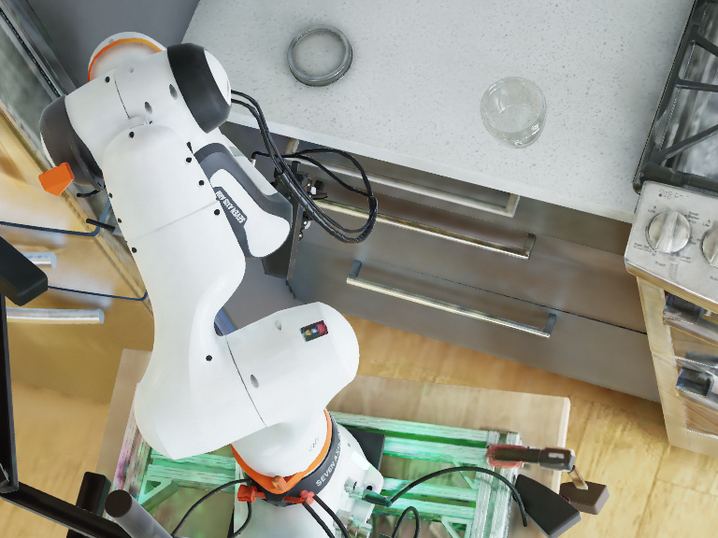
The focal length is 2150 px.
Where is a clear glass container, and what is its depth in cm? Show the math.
Position in the image: (519, 127)
Edges: (513, 76), (513, 148)
Span in the image = 148 - 76 = 72 px
Actual span ~ 9.2 cm
Distance = focal length * actual span / span in the image = 2150 * 9.2 / 72 = 274.7 cm
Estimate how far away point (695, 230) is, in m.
2.69
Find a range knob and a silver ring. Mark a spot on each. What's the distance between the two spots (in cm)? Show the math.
Range knob: pixel (674, 227), depth ~ 268.3 cm
Silver ring: pixel (348, 59), depth ~ 288.0 cm
Difference in the image plane ~ 46.7 cm
Depth difference = 288.0 - 268.3 = 19.7 cm
Distance = sqrt(difference in the image plane**2 + depth difference**2) = sqrt(46.7**2 + 19.7**2) = 50.7 cm
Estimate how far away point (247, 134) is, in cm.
300.7
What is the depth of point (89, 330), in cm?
331.7
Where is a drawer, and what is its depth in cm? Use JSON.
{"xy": [454, 306], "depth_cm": 331.4}
